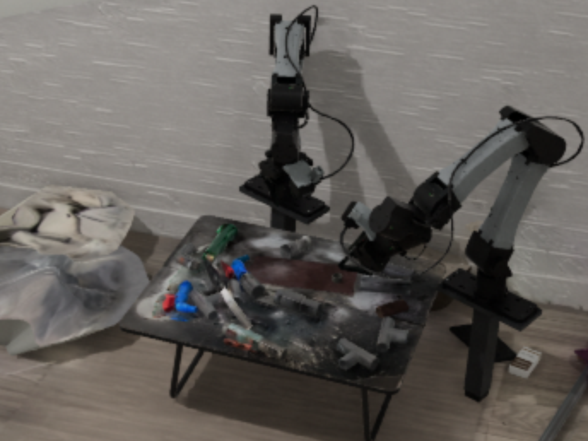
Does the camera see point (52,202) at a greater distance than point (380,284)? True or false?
True
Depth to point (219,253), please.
2.98 m
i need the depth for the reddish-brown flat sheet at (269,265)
2.95 m
